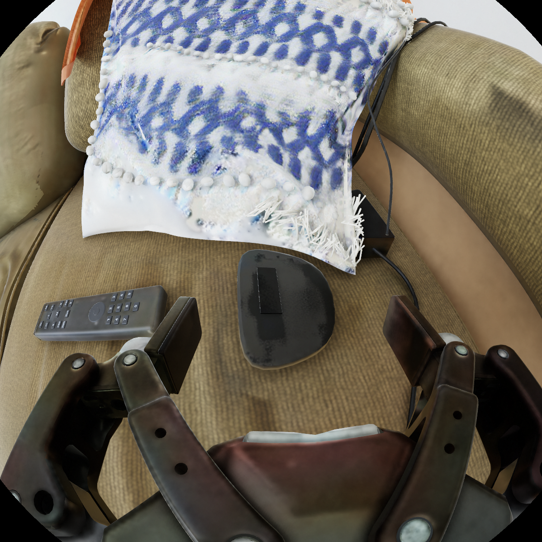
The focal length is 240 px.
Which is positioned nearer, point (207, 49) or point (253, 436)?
point (253, 436)

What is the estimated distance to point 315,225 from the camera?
20.8 centimetres

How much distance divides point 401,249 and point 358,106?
0.176m

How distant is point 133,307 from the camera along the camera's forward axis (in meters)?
0.175

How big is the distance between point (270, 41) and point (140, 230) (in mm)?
254

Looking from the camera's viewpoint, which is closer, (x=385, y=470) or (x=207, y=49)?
(x=385, y=470)

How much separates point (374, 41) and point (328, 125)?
13.0 cm

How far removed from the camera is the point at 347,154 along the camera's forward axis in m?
0.206

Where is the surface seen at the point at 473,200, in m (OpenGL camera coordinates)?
(0.191, 0.066, -0.161)

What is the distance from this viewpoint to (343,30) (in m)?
0.151

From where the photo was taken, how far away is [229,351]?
0.575 ft

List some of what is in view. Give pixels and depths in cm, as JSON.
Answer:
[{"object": "black remote control", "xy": [97, 312], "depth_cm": 17.4}, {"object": "black cable", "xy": [377, 112], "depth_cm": 21.0}]

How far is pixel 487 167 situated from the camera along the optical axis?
0.409ft

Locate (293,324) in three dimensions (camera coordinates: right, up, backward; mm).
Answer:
(15, -36, -155)

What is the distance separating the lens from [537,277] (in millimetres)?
105

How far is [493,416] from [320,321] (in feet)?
0.402

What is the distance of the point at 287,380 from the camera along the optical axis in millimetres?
157

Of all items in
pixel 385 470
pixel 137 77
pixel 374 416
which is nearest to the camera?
pixel 385 470
